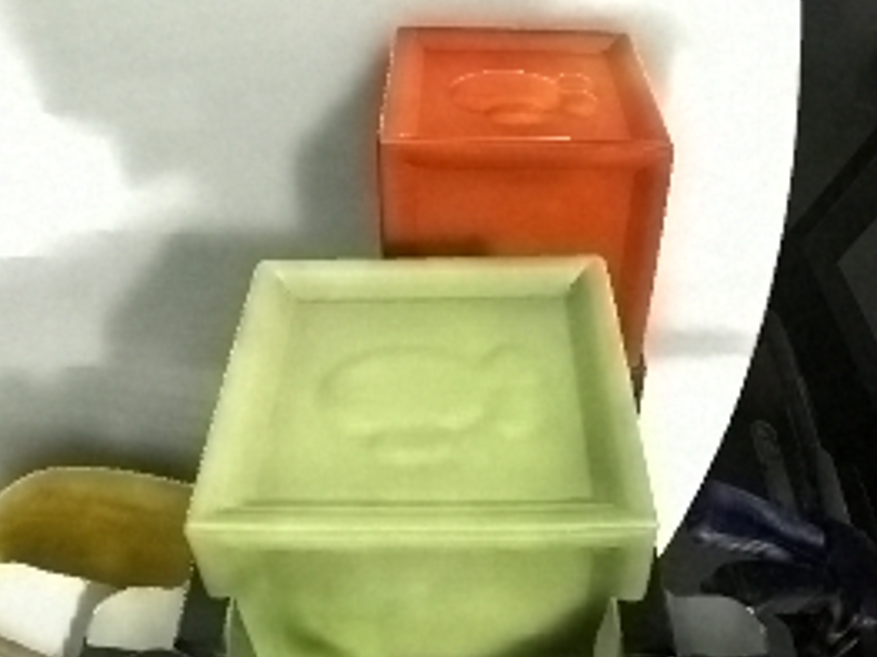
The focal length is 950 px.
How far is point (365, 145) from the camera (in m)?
0.231
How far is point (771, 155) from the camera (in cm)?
23.1
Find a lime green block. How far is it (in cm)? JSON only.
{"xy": [435, 395], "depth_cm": 12.2}
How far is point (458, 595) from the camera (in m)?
0.110
